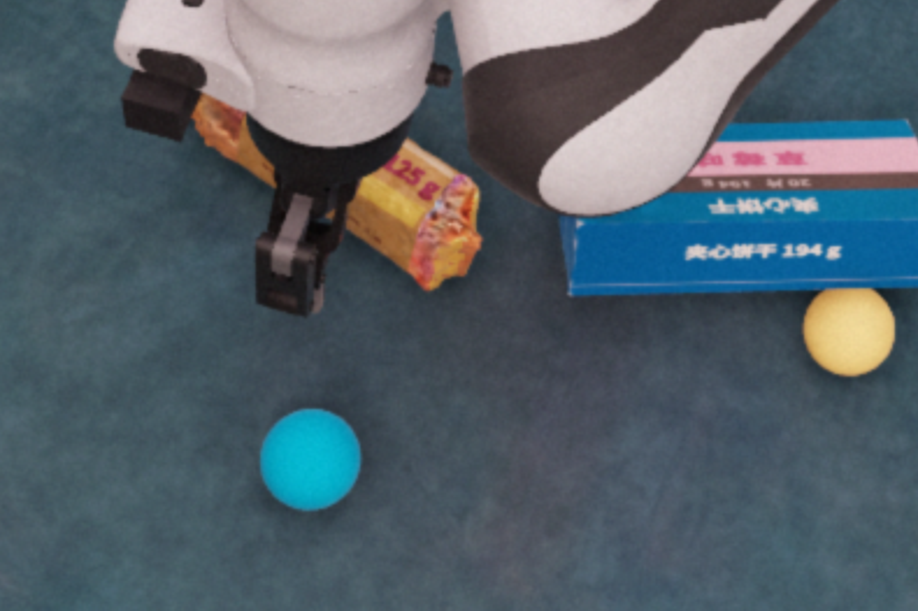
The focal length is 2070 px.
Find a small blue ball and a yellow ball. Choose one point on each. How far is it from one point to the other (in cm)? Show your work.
Small blue ball: pixel (291, 451), depth ≈ 102.2 cm
Yellow ball: pixel (868, 324), depth ≈ 110.6 cm
Offset in the image plane ≈ 29.8 cm
Depth offset = 110.6 - 102.2 = 8.4 cm
Total distance = √(offset in the image plane² + depth offset²) = √(29.8² + 8.4²) = 31.0 cm
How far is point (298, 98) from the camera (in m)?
0.845
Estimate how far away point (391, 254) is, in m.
1.121
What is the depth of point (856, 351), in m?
1.106
